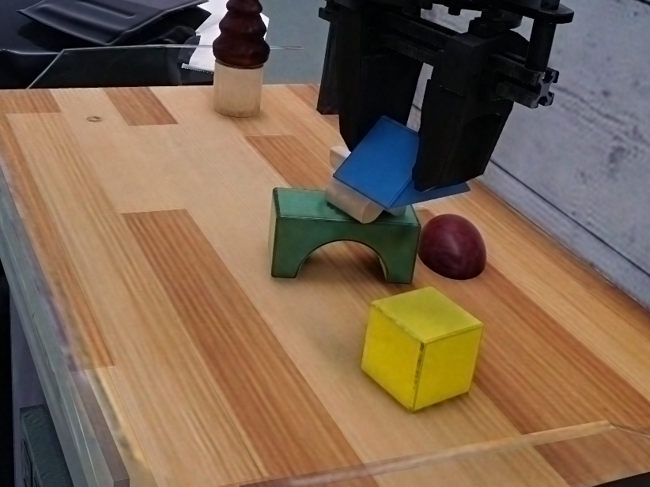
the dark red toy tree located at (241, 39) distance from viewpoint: 557 mm
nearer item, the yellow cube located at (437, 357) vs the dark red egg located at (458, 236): the yellow cube
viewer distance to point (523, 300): 417 mm
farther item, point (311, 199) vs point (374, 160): point (311, 199)
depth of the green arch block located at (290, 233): 399 mm
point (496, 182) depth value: 518 mm
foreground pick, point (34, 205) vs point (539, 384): point (539, 384)
